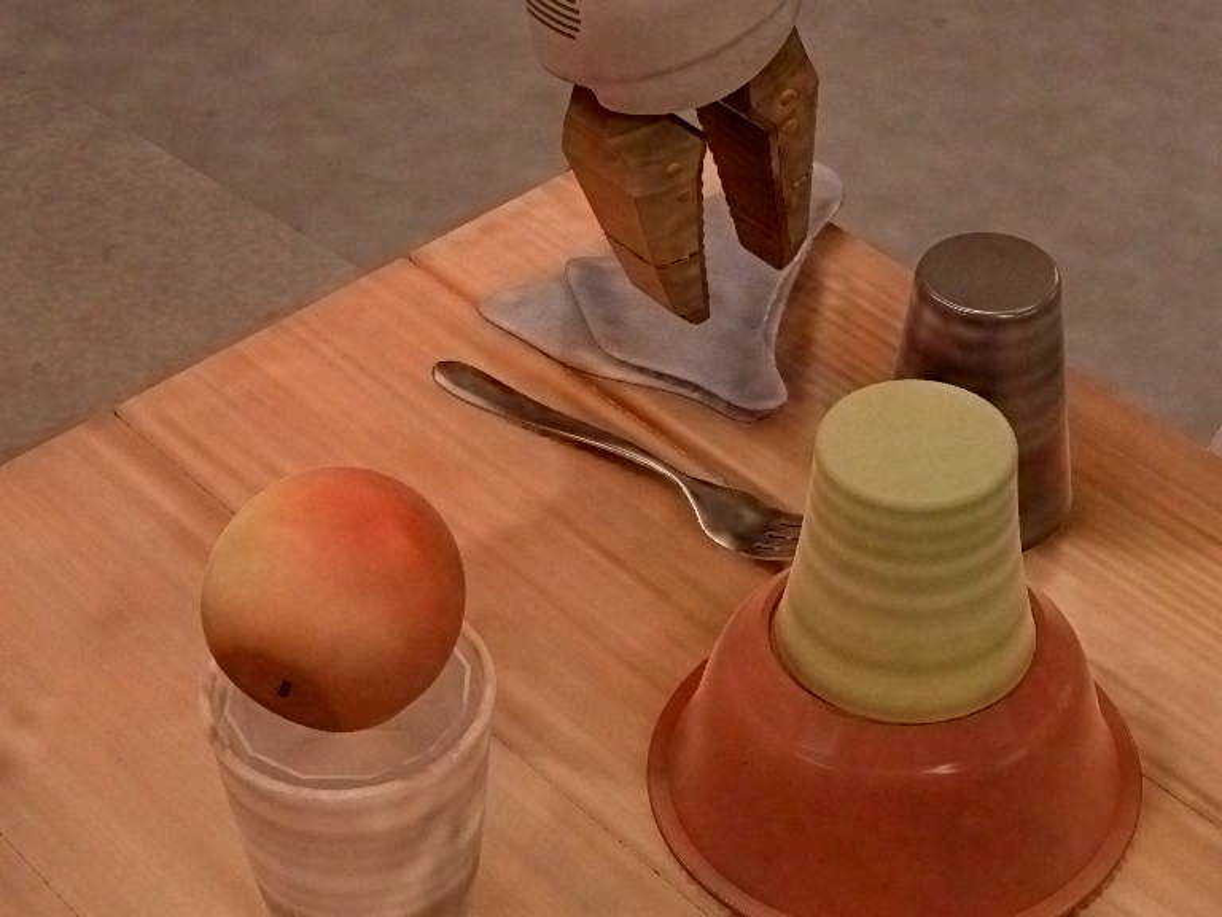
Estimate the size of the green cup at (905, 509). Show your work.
Physical span ≈ 10.4 cm
Opposite edges: (905, 380), (905, 722)
Apparent span = 722 − 380 = 342 px
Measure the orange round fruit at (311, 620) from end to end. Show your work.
Physical span ≈ 7.4 cm
Opposite edges: (241, 691), (430, 503)
Apparent span = √((430 − 241)² + (691 − 503)²) = 267 px
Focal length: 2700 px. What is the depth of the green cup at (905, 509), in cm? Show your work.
Depth = focal length × physical span / apparent span = 2700 × 10.4 / 342 = 82.1 cm
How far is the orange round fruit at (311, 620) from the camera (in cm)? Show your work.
Depth = focal length × physical span / apparent span = 2700 × 7.4 / 267 = 74.8 cm
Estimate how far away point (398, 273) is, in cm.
112.3
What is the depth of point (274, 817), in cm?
76.6
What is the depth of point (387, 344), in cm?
108.7
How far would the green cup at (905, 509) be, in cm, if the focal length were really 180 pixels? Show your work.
Depth = focal length × physical span / apparent span = 180 × 10.4 / 342 = 5.5 cm
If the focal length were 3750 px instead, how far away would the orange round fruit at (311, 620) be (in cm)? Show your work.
Depth = focal length × physical span / apparent span = 3750 × 7.4 / 267 = 103.9 cm
